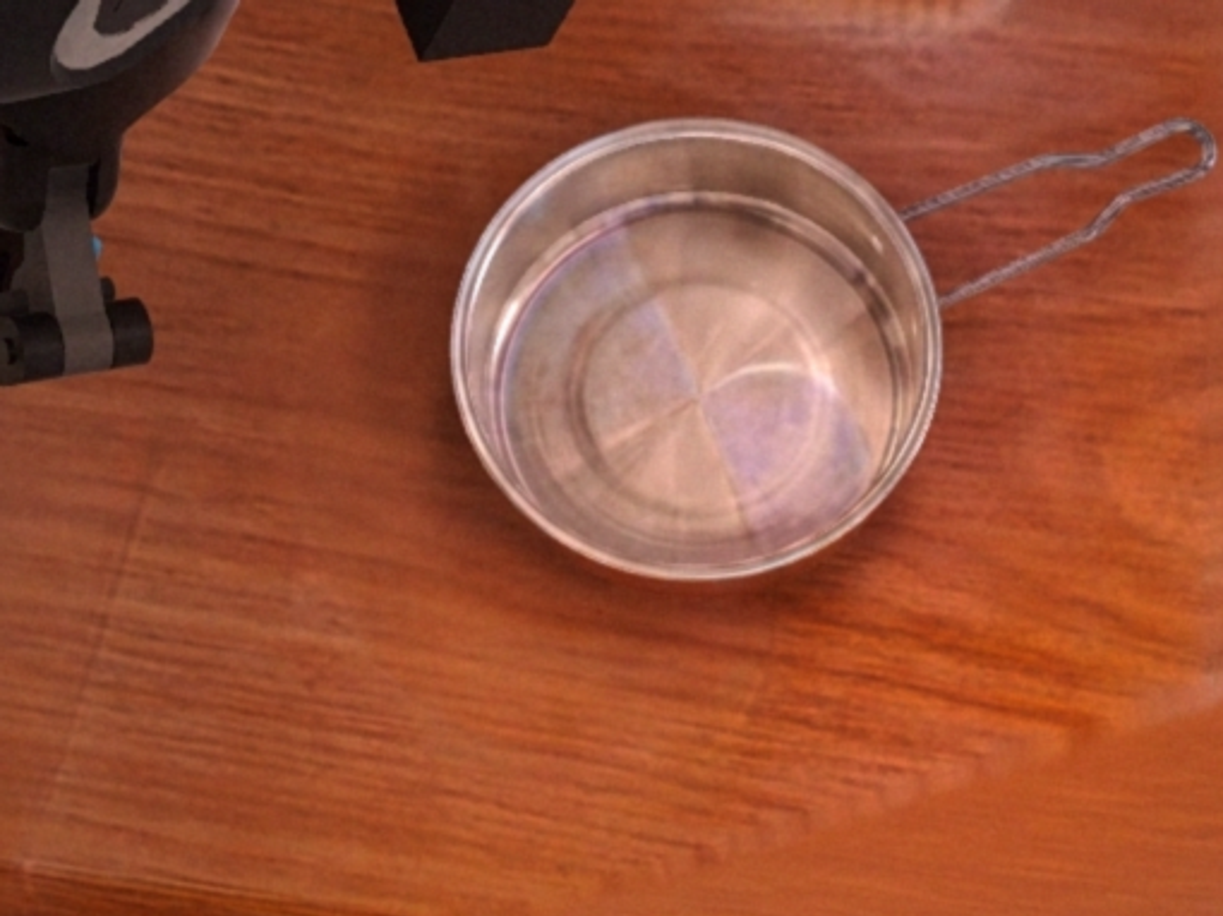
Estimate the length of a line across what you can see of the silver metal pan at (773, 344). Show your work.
True size ~ 8.2 cm
Edges: (657, 120), (937, 394)
Size in pixels = sqrt((937 - 657)**2 + (394 - 120)**2) = 392 px
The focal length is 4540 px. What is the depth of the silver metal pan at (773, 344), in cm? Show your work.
Distance from the camera = focal length * true size / size in pixels = 4540 * 8.2 / 392 = 95.0 cm
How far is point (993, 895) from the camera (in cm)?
90.6
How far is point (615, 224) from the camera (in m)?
0.949
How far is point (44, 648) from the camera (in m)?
0.921
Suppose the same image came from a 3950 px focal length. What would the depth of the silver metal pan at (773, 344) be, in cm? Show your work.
Distance from the camera = focal length * true size / size in pixels = 3950 * 8.2 / 392 = 82.6 cm
